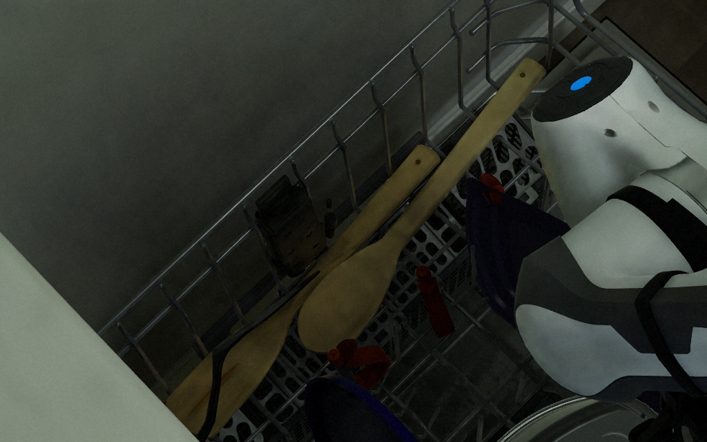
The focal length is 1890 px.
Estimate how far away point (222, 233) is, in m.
1.77
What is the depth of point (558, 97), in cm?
114.1
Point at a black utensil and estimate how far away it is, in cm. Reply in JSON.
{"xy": [217, 351], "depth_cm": 143.7}
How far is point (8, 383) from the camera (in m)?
1.09
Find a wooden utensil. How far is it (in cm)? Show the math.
Location: (328, 316)
Edges: (306, 350), (537, 62)
Span in pixels = √((537 - 306)² + (350 - 62)²) = 369 px
Real span ≈ 30.6 cm
Distance = focal length × real span / span in pixels = 1890 × 30.6 / 369 = 156.7 cm
